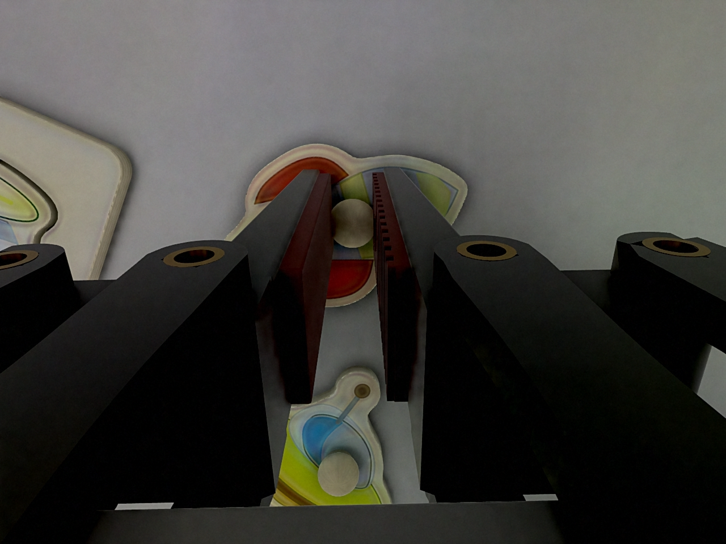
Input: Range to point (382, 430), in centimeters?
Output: 15.5 cm.
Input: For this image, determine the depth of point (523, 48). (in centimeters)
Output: 12.7 cm.
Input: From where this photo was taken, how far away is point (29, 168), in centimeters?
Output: 12.4 cm.
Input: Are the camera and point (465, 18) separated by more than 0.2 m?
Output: No.
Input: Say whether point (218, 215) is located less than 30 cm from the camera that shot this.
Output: Yes.
